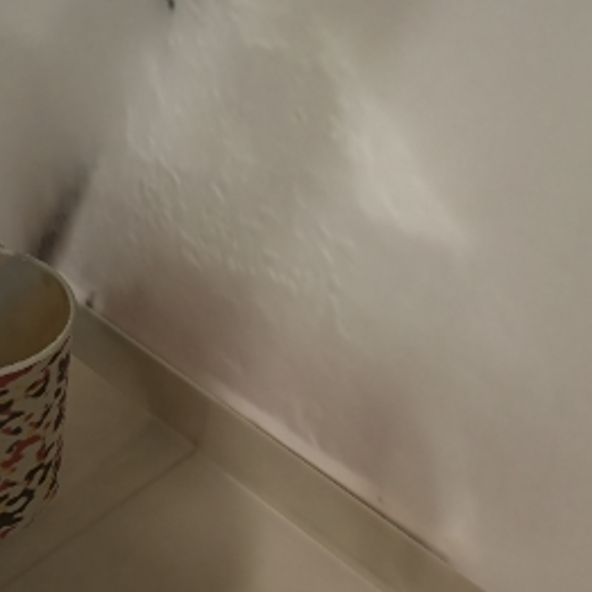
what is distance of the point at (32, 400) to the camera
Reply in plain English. Close to 81.8 cm.
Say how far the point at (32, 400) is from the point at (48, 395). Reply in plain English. approx 2.4 cm
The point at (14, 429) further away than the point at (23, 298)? no
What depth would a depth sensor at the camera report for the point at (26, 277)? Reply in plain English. Estimated at 93.5 cm.
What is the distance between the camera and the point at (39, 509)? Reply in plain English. The point at (39, 509) sits about 93.0 cm away.
